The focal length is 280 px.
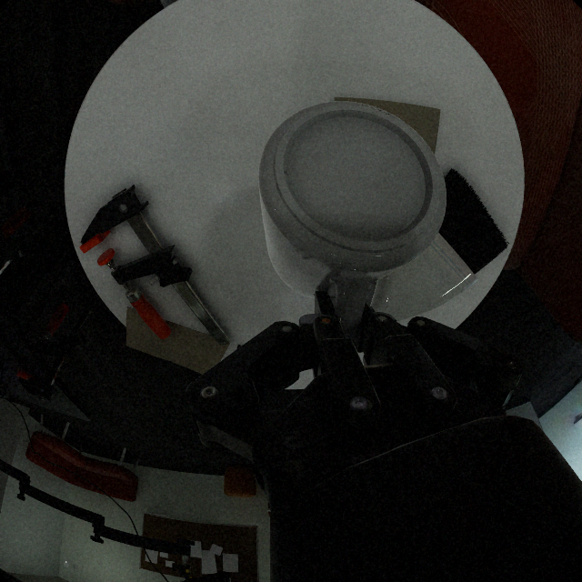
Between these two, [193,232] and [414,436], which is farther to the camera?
[193,232]

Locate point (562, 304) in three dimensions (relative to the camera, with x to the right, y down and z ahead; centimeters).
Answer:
(77.4, 3.8, 52.7)

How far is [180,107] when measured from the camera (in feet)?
0.655

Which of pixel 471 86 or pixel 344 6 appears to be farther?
pixel 471 86

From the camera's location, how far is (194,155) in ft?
0.761

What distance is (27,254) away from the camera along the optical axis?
345 mm

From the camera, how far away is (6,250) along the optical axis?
23.3cm

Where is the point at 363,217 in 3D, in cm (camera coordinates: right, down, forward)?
(2.8, -2.8, 10.2)

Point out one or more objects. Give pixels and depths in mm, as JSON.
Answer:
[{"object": "white mug", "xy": [329, 183], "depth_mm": 103}, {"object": "bar clamp", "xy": [114, 215], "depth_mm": 250}]

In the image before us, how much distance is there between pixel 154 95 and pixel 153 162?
68mm

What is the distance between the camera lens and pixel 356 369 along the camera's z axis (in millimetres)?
85

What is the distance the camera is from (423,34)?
0.152 metres

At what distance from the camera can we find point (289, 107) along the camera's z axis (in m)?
0.208

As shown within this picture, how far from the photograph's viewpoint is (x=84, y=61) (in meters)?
0.553

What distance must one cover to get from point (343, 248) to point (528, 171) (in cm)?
73.7

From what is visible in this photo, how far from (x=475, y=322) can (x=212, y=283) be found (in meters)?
1.833

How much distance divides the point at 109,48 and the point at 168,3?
0.332 metres
